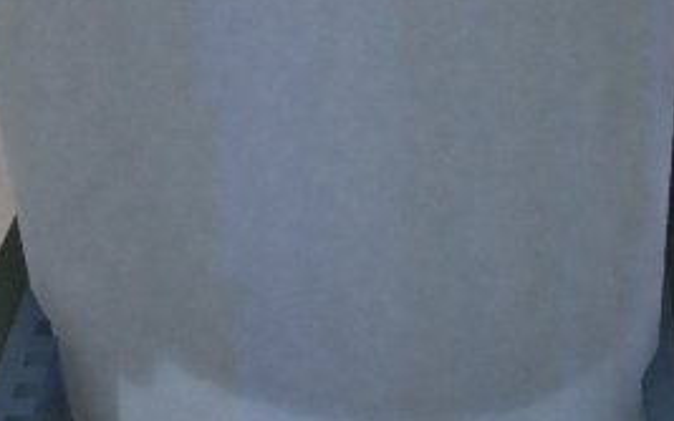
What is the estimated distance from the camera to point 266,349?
0.138 metres

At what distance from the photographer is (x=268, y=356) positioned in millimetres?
139

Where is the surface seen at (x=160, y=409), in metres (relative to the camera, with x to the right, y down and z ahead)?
(-0.014, 0.016, 0.149)

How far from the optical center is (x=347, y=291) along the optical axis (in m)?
0.132

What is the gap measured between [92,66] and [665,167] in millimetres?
43

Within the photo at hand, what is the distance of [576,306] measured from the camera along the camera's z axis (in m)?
0.136

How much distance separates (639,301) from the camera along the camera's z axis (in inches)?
5.58

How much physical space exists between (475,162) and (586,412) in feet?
0.093

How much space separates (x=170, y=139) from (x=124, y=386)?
2.9 cm

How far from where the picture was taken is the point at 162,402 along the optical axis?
148 mm

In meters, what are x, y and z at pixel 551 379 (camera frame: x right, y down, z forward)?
(0.016, 0.013, 0.139)

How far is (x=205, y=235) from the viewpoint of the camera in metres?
0.133

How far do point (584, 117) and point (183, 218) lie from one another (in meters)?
0.030

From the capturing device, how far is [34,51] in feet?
0.441

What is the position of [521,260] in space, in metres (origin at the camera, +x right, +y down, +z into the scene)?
(0.013, 0.004, 0.131)

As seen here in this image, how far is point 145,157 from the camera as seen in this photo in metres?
0.132
